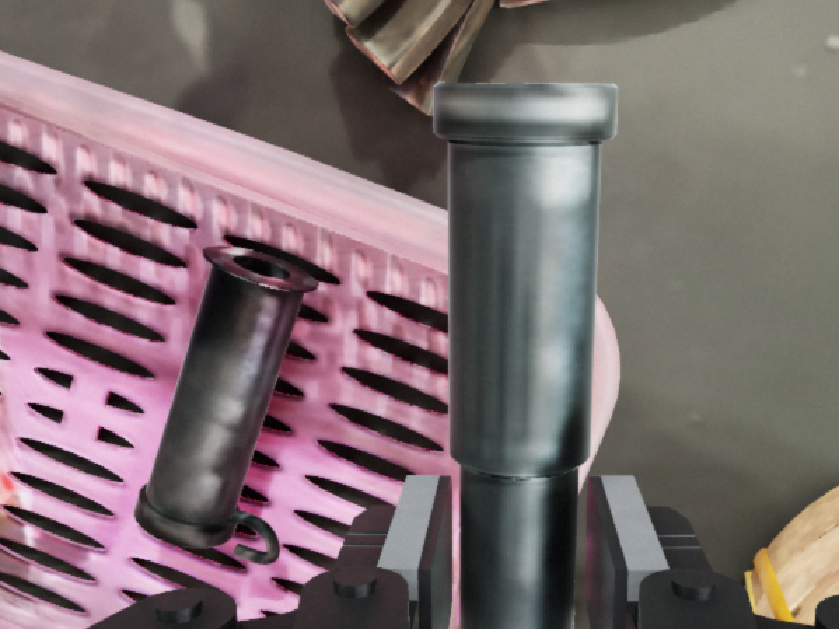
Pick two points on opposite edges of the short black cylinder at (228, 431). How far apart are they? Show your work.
True size ≈ 8.4 cm
Endpoints: (203, 547), (268, 255)
Size in pixels = √((268 − 203)² + (547 − 255)²) = 299 px
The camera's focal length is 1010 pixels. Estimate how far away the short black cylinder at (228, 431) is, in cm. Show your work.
Distance from the camera = focal length × true size ÷ size in pixels = 1010 × 8.4 ÷ 299 = 28.4 cm
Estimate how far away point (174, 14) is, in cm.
28.3
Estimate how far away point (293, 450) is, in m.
0.301
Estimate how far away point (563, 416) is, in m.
0.142
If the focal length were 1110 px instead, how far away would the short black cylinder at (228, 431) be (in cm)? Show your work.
Distance from the camera = focal length × true size ÷ size in pixels = 1110 × 8.4 ÷ 299 = 31.2 cm
